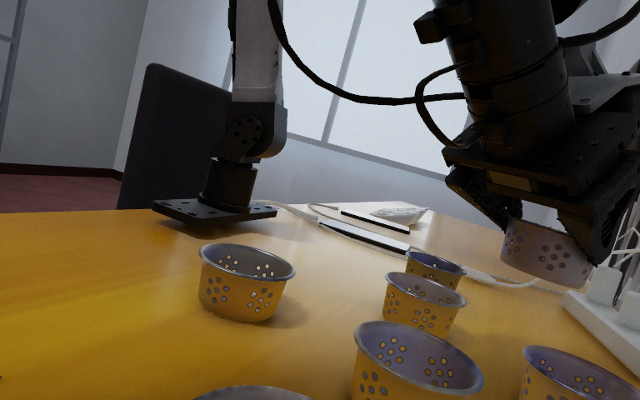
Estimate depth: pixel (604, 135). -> 245 millimetres.
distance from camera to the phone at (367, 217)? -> 936 millimetres.
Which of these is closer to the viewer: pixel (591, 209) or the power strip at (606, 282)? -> Pixel (591, 209).
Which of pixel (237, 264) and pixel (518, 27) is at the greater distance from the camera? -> Pixel (237, 264).
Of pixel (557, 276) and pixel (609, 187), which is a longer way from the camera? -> Pixel (557, 276).
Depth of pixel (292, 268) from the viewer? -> 327 millimetres.
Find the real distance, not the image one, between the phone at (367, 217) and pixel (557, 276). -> 643 millimetres.
